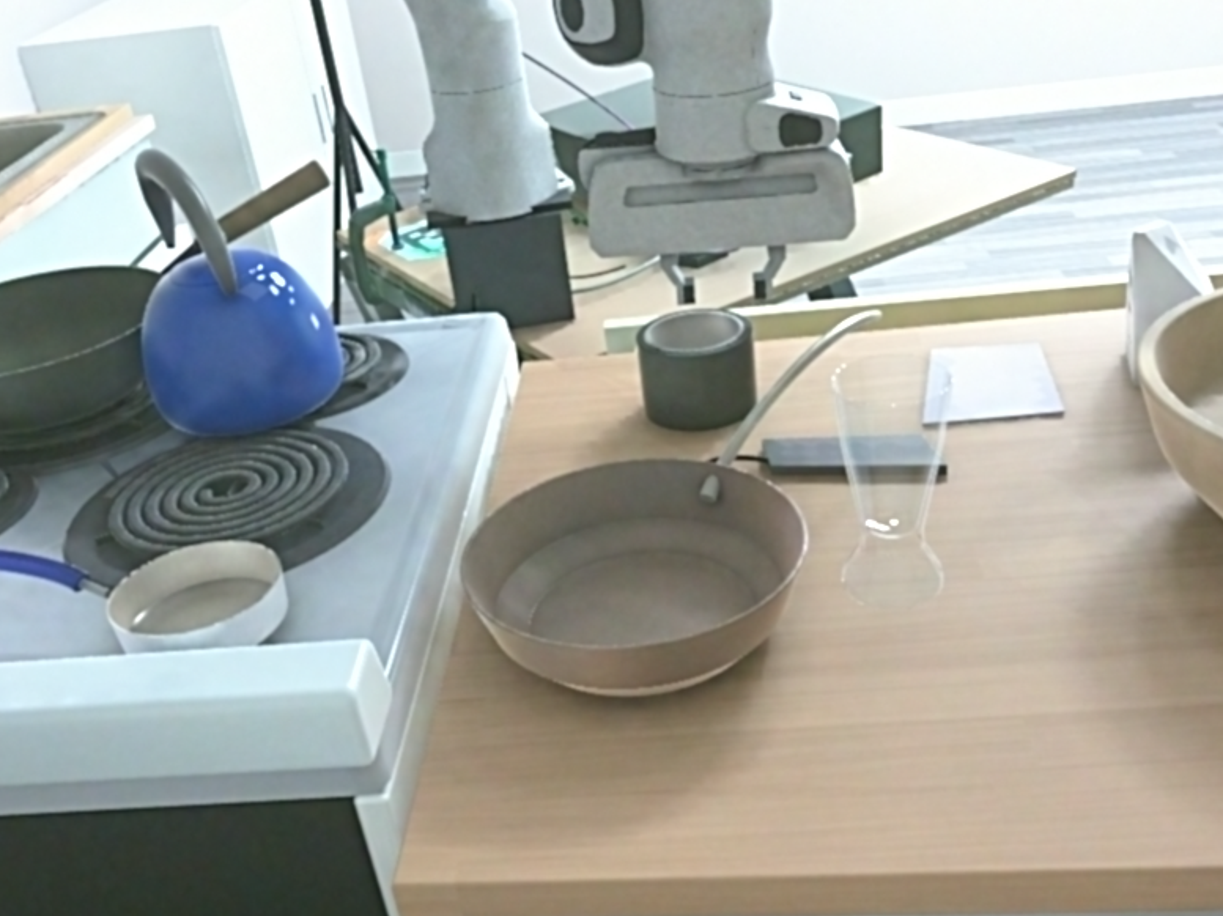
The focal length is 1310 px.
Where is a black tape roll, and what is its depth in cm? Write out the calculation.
Pixel: (693, 343)
Opposite edges: (639, 373), (755, 366)
Apparent size = sqrt((755 - 639)**2 + (373 - 366)**2) = 116 px
Actual size ~ 9.1 cm
Depth = focal length * actual size / apparent size = 1310 * 9.1 / 116 = 102.8 cm
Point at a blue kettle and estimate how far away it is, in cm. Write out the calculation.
Pixel: (277, 329)
Opposite edges: (152, 293), (312, 286)
Apparent size = sqrt((312 - 152)**2 + (293 - 286)**2) = 160 px
Actual size ~ 11.9 cm
Depth = focal length * actual size / apparent size = 1310 * 11.9 / 160 = 97.4 cm
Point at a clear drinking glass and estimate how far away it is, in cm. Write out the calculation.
Pixel: (882, 398)
Opposite edges: (892, 354), (892, 608)
Apparent size = 608 - 354 = 254 px
Actual size ~ 15.4 cm
Depth = focal length * actual size / apparent size = 1310 * 15.4 / 254 = 79.4 cm
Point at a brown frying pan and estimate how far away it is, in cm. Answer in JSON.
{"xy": [608, 595], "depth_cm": 83.9}
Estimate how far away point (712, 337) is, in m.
1.066
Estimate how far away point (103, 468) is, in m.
1.023
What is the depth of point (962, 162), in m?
1.892
